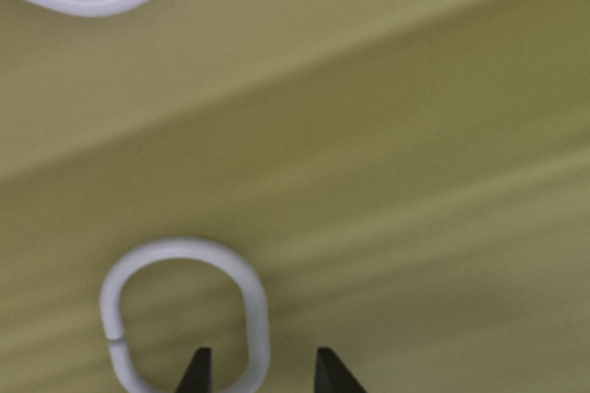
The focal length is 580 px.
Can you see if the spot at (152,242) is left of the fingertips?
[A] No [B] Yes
B
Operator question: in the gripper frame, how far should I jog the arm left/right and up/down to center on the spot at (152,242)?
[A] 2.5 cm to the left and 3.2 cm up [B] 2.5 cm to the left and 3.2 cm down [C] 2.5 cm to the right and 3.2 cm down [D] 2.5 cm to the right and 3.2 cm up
A
